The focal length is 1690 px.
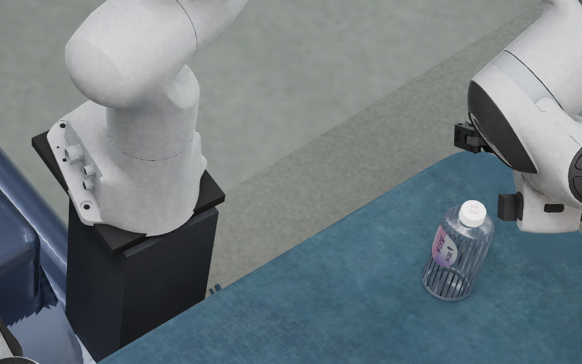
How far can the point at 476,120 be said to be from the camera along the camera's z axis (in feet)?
5.47

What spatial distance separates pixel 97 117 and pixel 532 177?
2.086 feet

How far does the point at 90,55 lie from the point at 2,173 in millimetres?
803

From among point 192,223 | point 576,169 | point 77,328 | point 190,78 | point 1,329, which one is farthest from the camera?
point 77,328

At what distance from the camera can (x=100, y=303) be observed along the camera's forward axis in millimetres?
2304

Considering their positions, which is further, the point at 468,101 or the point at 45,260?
the point at 45,260

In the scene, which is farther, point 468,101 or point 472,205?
point 472,205

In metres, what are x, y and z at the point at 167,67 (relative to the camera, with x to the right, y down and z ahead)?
(-0.136, -0.127, 1.871)

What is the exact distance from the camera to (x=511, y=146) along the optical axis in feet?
5.39

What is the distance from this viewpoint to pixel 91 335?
240.2 centimetres

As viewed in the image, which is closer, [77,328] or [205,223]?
[205,223]

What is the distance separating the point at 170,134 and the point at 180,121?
0.070ft

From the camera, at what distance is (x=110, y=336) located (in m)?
2.33

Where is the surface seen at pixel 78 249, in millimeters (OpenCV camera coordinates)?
(-288, 91, 2288)

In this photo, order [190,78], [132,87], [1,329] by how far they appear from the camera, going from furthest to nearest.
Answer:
[190,78] → [132,87] → [1,329]

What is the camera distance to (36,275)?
2.16 meters

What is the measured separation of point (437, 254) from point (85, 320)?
0.57 meters

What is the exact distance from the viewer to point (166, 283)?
225.7 cm

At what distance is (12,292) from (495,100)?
78.1 cm

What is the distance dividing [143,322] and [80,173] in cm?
25.0

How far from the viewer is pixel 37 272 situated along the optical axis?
2157 mm

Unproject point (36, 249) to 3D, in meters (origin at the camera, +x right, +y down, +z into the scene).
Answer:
(-0.318, 0.084, 2.113)

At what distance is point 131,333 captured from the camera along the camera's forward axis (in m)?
2.31
